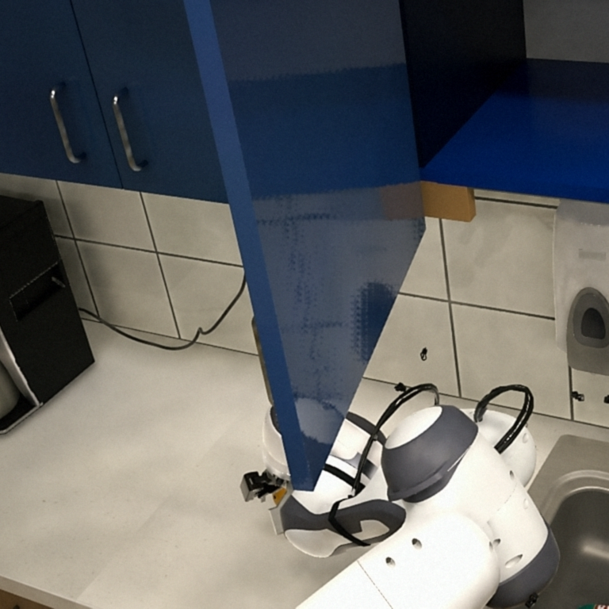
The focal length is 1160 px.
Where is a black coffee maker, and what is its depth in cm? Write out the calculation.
Position in the image: (42, 304)
Opposite edges: (23, 199), (23, 420)
Size in the image = 420 - 199 = 221 px
Actual size ≈ 40.7 cm
Distance from the camera = focal length · actual size / size in the image = 1160 · 40.7 / 221 = 213.6 cm
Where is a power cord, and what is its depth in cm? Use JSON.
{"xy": [201, 332], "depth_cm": 212.5}
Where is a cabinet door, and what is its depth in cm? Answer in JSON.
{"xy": [342, 217], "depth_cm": 106.6}
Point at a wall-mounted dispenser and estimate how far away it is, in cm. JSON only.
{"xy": [596, 333], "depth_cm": 166.1}
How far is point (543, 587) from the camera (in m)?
1.135
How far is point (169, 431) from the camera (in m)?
2.052
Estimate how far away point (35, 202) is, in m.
2.065
